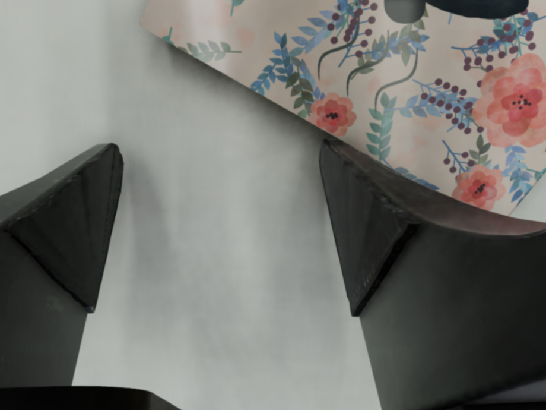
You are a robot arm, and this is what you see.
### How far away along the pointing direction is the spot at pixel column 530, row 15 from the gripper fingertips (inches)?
0.6

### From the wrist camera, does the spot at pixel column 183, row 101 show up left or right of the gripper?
left

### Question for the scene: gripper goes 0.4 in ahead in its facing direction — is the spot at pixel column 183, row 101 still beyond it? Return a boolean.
true

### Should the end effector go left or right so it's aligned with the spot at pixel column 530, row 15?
right

